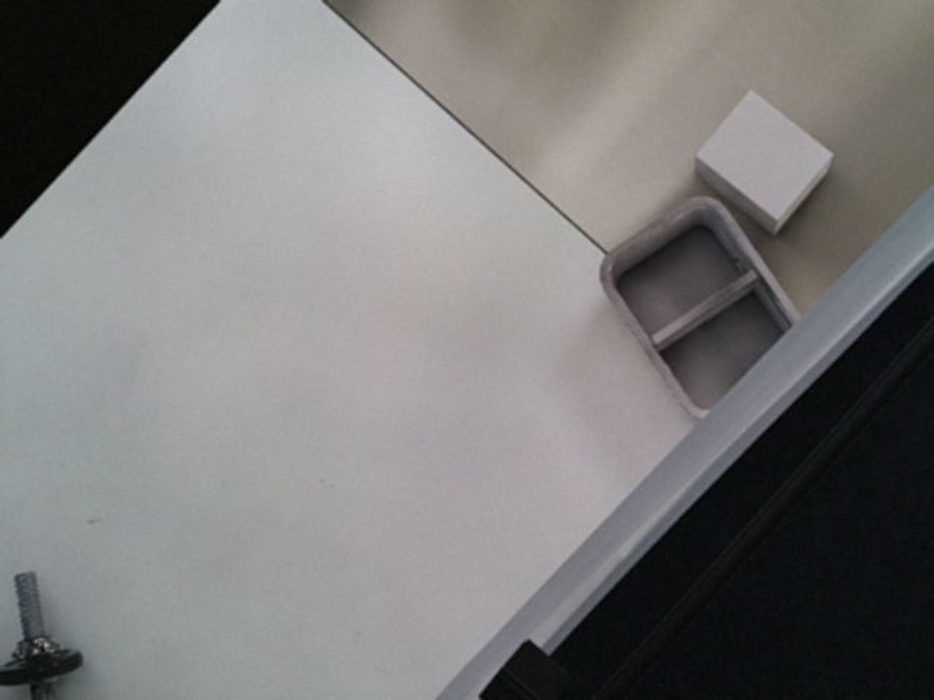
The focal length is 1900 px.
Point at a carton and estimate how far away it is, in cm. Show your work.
Pixel: (763, 169)
Edge pixels: (718, 127), (805, 196)
Size in the image = sqrt((805 - 718)^2 + (196 - 127)^2) = 111 px
True size: about 11.8 cm
Distance = focal length * true size / size in the image = 1900 * 11.8 / 111 = 202.0 cm
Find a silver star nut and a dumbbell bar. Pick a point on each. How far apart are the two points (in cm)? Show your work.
Silver star nut: pixel (24, 649), depth: about 200.4 cm
Dumbbell bar: pixel (34, 610), depth: about 201.7 cm
Gap across the image: about 4.0 cm
Depth gap = 201.7 - 200.4 = 1.3 cm
Distance = sqrt(gap across the image^2 + depth gap^2) = sqrt(4.0^2 + 1.3^2) = 4.2 cm
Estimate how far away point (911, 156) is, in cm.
202.7
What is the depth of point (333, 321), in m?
2.075
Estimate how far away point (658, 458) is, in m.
2.020
